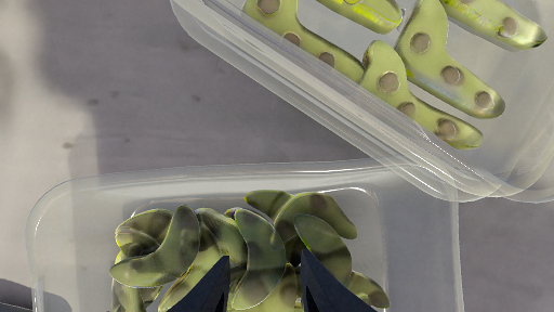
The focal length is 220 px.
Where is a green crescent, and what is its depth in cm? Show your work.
Position in the image: (267, 243)
Edges: (257, 304), (261, 216)
Size in the image = sqrt((261 - 257)^2 + (304 - 216)^2) = 88 px
Actual size: about 4.4 cm
Distance = focal length * actual size / size in the image = 220 * 4.4 / 88 = 11.0 cm
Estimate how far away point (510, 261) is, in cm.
14.5
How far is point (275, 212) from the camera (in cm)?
12.2
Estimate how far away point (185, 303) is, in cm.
6.4
